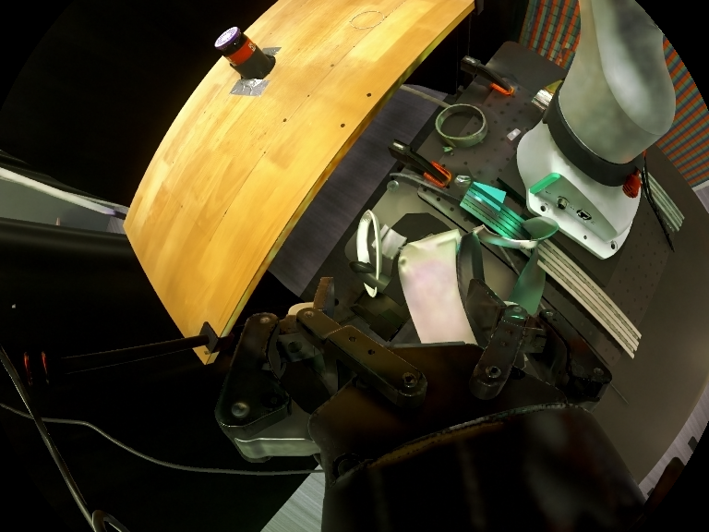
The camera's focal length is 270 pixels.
In this photo, of the black taped holder at pixel (x=256, y=67) and the jar at pixel (x=242, y=43), the one closer to the camera is the jar.
The depth at point (x=219, y=6) is 22.1 inches.
For the ring at pixel (x=459, y=142) versus point (x=251, y=366), the deeper object is the ring at pixel (x=459, y=142).
Point (x=493, y=141) appears at a camera distance of 14.0 inches.
Out of point (x=479, y=291) and point (x=451, y=291), closest to the camera is point (x=479, y=291).
The distance separating point (x=451, y=291) and the jar at pixel (x=242, y=43) is roughly 24.8 inches.
Between point (x=285, y=16) and point (x=129, y=465), the one closer to the camera is point (x=129, y=465).
